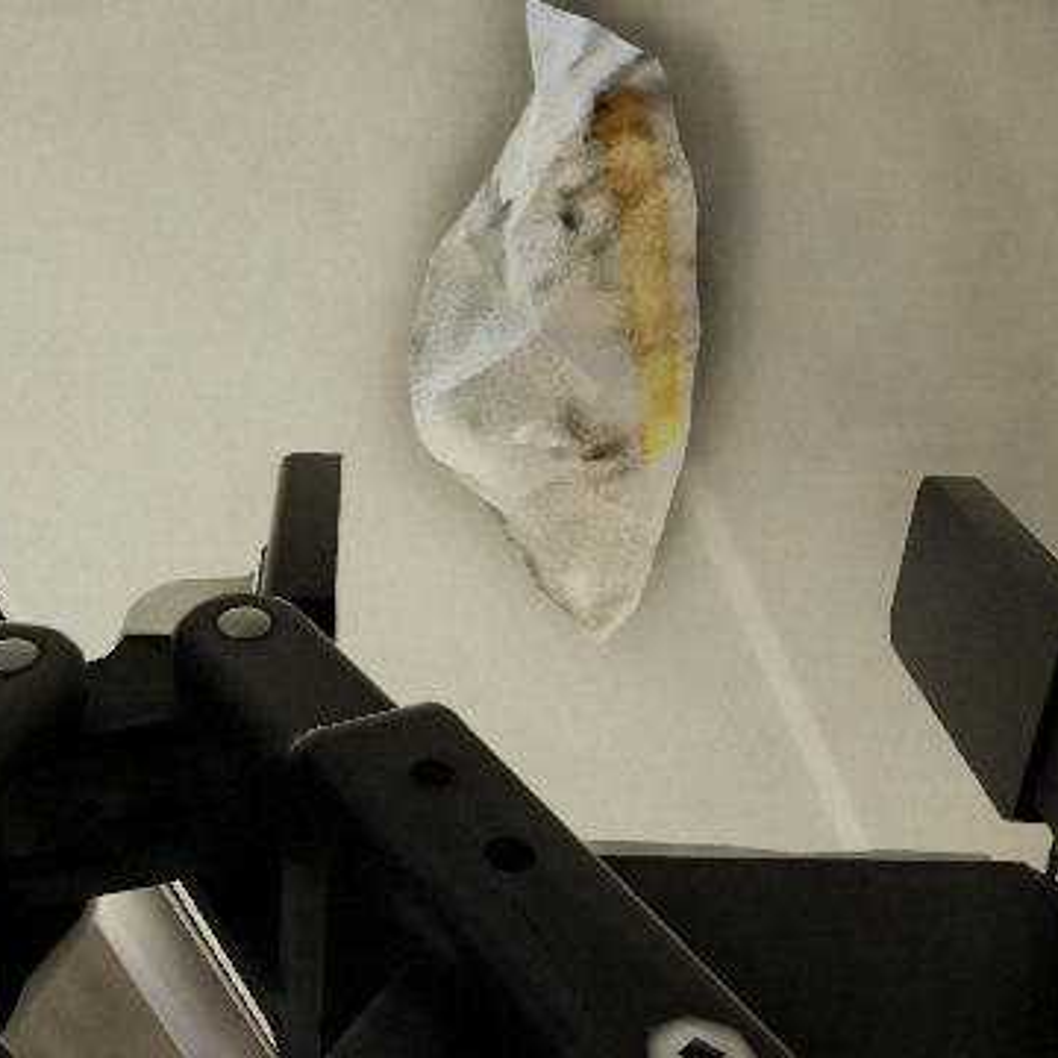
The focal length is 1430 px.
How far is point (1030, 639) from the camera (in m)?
0.14
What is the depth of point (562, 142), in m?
0.18
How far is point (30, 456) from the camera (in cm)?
22.3
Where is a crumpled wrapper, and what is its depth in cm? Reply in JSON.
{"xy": [542, 357], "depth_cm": 19.4}
